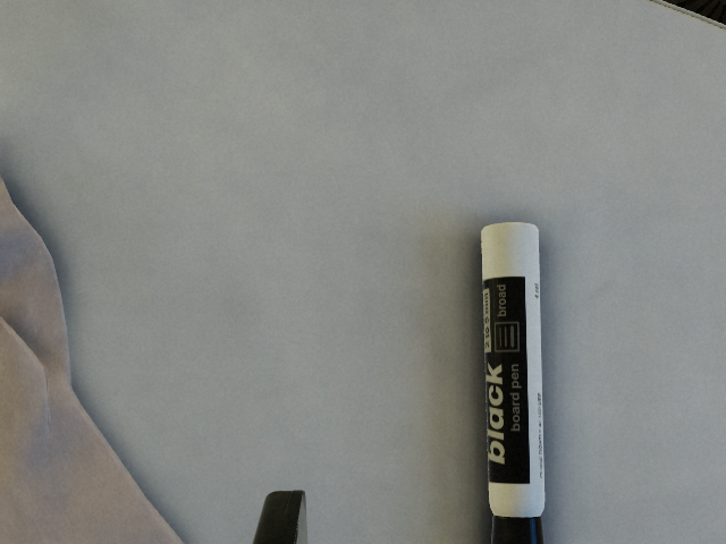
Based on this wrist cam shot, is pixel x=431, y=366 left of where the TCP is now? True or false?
true
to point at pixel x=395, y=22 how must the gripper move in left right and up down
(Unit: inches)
0.9 inches to the left and 4.2 inches up to line up with pixel x=395, y=22.
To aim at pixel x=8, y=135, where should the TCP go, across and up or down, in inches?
Approximately 6.1 inches to the left and 2.6 inches up.
